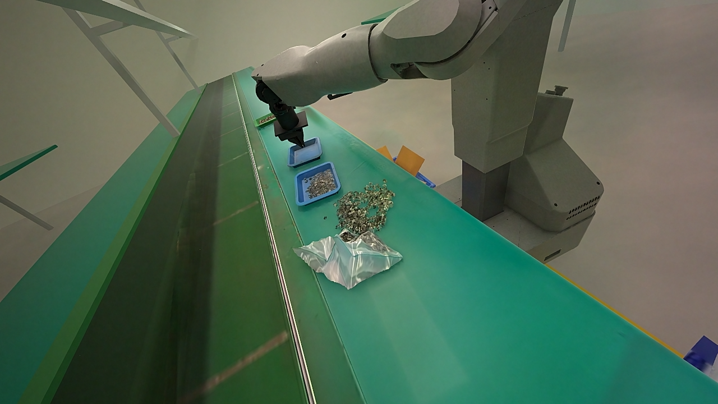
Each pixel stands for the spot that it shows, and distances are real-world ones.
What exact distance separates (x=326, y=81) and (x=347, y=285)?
1.260 ft

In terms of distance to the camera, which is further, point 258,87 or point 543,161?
point 543,161

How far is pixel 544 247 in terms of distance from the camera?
2.865 ft

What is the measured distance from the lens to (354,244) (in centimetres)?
37.4

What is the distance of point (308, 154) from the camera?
0.788m

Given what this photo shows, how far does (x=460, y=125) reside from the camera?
798mm

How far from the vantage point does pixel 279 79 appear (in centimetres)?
50.0

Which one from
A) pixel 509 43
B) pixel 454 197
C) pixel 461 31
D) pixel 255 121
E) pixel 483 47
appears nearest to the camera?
pixel 461 31

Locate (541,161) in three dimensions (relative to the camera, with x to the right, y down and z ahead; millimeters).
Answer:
(667, -149, 857)

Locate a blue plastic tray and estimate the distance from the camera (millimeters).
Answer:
(300, 193), 608 millimeters

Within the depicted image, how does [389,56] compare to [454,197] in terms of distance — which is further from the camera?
[454,197]

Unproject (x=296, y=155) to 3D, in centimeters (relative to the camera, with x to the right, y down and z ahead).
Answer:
(-21.5, -15.9, 80.8)

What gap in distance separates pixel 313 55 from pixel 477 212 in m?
0.838

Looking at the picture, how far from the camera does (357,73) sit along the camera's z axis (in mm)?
423

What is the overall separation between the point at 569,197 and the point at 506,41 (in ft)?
1.927

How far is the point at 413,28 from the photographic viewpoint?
0.339 m

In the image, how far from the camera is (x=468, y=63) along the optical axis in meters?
0.363

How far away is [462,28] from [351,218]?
35.5cm
